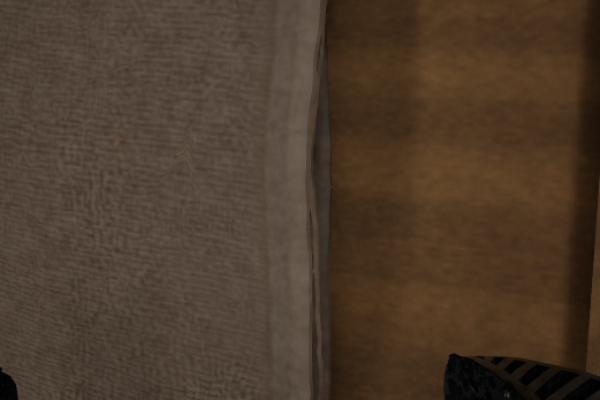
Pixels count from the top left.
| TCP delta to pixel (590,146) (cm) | 7.9 right, 0.7 up, 7.9 forward |
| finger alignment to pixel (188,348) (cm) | 2.3 left, 5.7 down |
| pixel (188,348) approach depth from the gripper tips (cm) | 9.2 |
